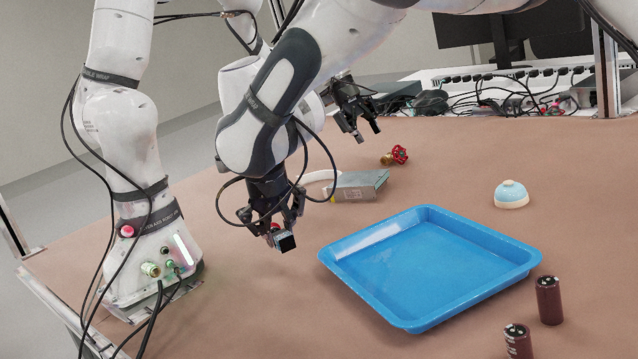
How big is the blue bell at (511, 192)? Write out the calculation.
Actual span: about 5.6 cm
Endpoints: (511, 180), (511, 208)
Apparent span = 208 - 180 = 28 px
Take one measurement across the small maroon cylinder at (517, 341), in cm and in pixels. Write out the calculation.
Actual span: about 3.0 cm
Endpoints: (505, 344), (531, 339)
Apparent span = sqrt((531 - 505)^2 + (344 - 339)^2) = 26 px
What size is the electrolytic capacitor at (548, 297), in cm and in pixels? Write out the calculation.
Actual span: about 6.6 cm
Endpoints: (545, 274), (552, 325)
Apparent span = sqrt((552 - 545)^2 + (325 - 274)^2) = 51 px
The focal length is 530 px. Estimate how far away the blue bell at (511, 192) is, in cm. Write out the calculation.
Depth = focal length * actual span / apparent span = 530 * 5.6 / 28 = 106.0 cm
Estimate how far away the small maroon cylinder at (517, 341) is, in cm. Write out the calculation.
Depth = focal length * actual span / apparent span = 530 * 3.0 / 26 = 61.2 cm
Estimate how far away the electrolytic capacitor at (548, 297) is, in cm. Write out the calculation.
Depth = focal length * actual span / apparent span = 530 * 6.6 / 51 = 68.6 cm
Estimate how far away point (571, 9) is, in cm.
183.6
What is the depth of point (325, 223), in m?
1.190
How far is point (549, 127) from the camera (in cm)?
136.2
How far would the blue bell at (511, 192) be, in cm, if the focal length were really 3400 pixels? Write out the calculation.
Depth = focal length * actual span / apparent span = 3400 * 5.6 / 28 = 680.0 cm
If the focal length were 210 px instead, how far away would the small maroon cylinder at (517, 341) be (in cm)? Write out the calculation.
Depth = focal length * actual span / apparent span = 210 * 3.0 / 26 = 24.2 cm
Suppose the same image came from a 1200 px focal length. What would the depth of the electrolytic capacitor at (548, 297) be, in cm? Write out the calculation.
Depth = focal length * actual span / apparent span = 1200 * 6.6 / 51 = 155.3 cm
